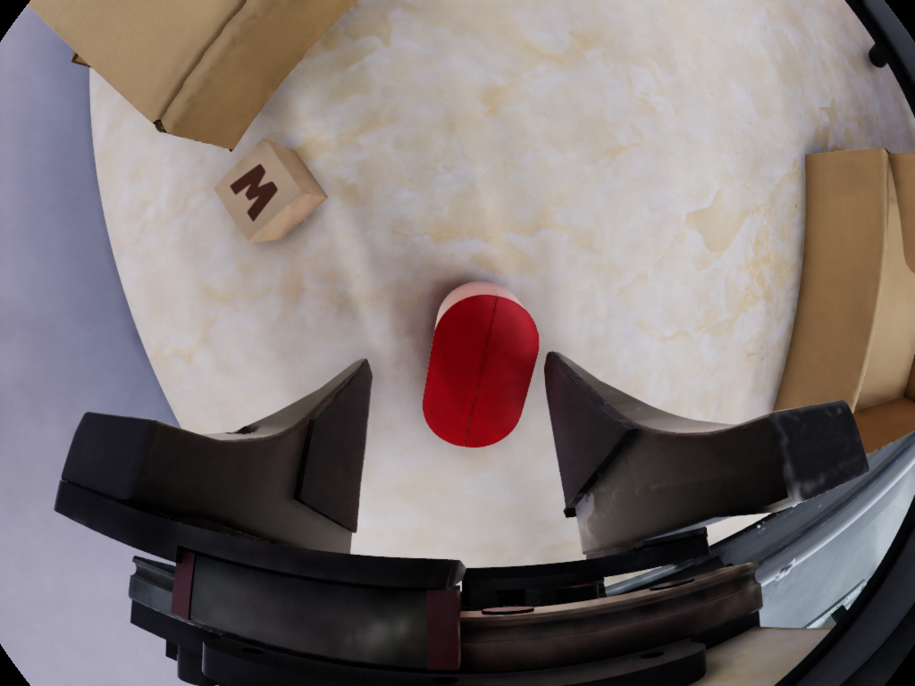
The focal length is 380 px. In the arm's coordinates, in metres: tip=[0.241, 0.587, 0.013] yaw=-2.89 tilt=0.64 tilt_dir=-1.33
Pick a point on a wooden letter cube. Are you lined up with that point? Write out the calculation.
Wooden letter cube: pixel (259, 185)
Spot straight below the gripper: (457, 334)
Offset right in the image ≈ -0.073 m
Offset up in the image ≈ 0.070 m
Image right, in the arm's axes = (cos(yaw), sin(yaw)) = (cos(-2.89), sin(-2.89)) = (-0.969, -0.249)
Image up, in the arm's axes = (-sin(yaw), cos(yaw)) = (0.249, -0.969)
Move = offset right × image right + offset up × image up = -0.073 × (-0.969, -0.249) + 0.070 × (0.249, -0.969) = (0.088, -0.050) m
Goal = tip + move = (0.241, 0.587) + (0.088, -0.050) = (0.329, 0.537) m
Distance to move = √(0.088² + (-0.050)²) = 0.101 m
Lined up (within 0.02 m)? 0.101 ≥ 0.02, so no
